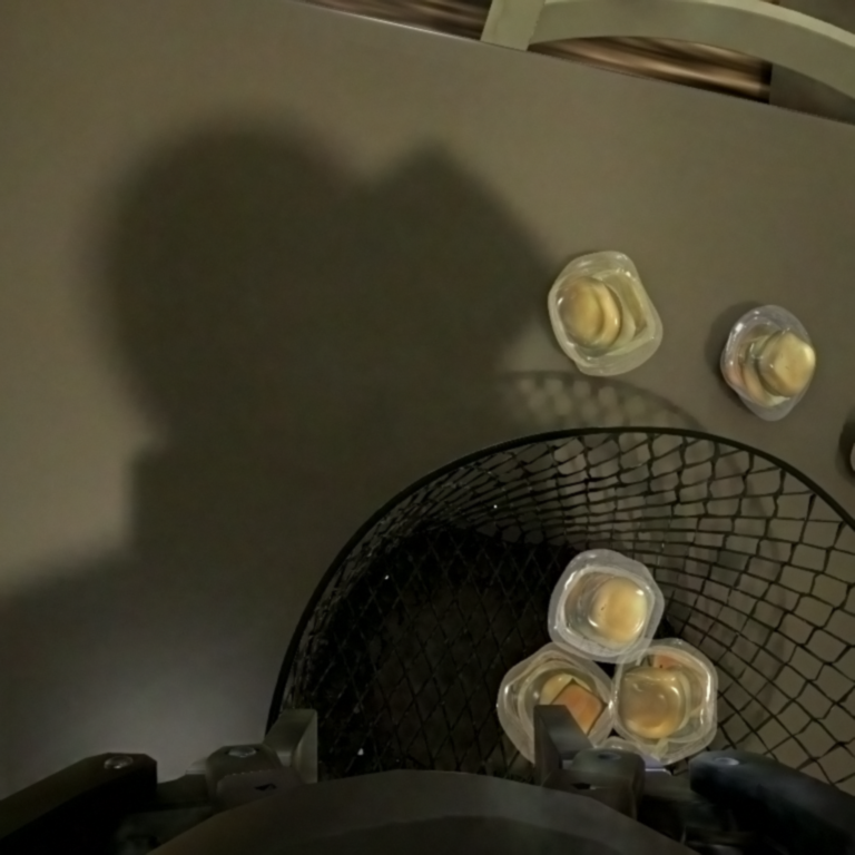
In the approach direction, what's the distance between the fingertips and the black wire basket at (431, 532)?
Estimated 0.136 m.

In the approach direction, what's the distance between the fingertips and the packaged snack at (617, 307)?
Estimated 0.119 m.

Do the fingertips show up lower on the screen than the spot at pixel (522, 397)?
Yes.

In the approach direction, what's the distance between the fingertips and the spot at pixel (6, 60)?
Estimated 0.112 m.

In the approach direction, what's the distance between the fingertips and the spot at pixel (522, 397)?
Estimated 0.152 m.

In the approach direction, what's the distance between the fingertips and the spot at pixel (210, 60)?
Estimated 0.130 m.

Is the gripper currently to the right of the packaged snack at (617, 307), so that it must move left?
no

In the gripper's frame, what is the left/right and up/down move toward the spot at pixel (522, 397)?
It's 0.039 m to the right and 0.096 m up.

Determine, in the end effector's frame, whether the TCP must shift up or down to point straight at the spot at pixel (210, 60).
Go up.

